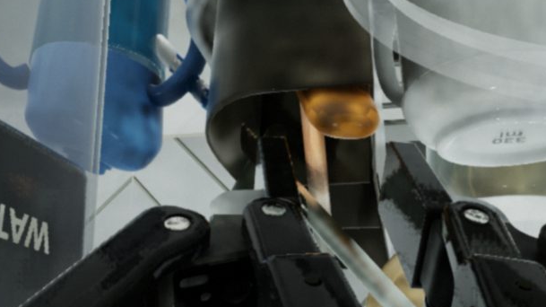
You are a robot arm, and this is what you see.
Depth-wise, the long thin rod at pixel (388, 289) exceeds the orange handled utensil at pixel (359, 110) by 0.064m.
In camera coordinates, the surface at (501, 110) has a depth of 0.230m.
Given the surface at (228, 174) and the surface at (169, 302), the farther one from the lens is the surface at (228, 174).
